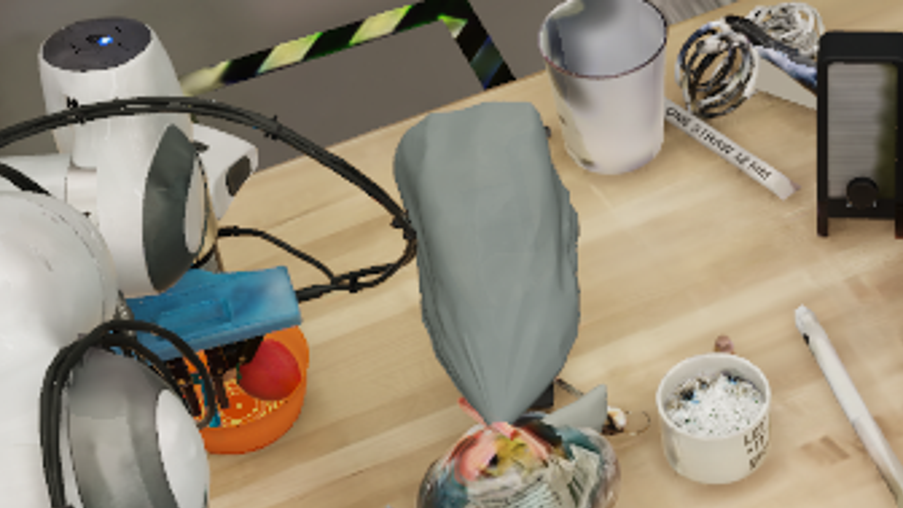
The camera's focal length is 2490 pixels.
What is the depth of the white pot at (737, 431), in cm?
178.7
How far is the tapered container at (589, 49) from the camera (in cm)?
191.7
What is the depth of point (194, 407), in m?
1.806
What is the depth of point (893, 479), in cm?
173.5
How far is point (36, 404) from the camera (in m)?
1.162
